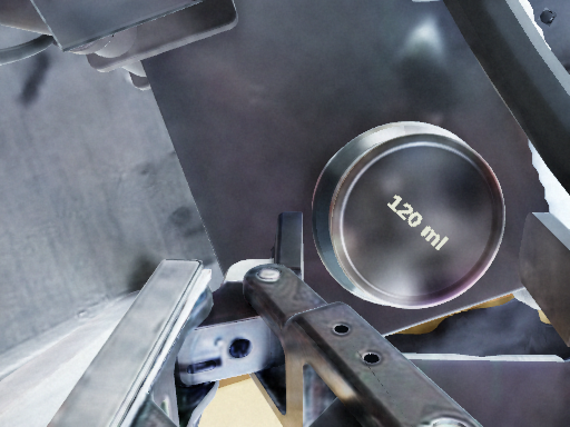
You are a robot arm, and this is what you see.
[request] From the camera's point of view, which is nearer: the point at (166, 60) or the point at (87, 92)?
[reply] Closer: the point at (166, 60)
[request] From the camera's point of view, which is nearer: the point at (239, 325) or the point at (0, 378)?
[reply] It looks like the point at (239, 325) is nearer.
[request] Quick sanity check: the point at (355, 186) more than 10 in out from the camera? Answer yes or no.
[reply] No.
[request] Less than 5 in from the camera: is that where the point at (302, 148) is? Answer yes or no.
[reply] No.
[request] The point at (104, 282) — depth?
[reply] 44.3 in or so.
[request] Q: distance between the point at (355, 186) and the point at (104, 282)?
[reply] Looks like 41.9 in.
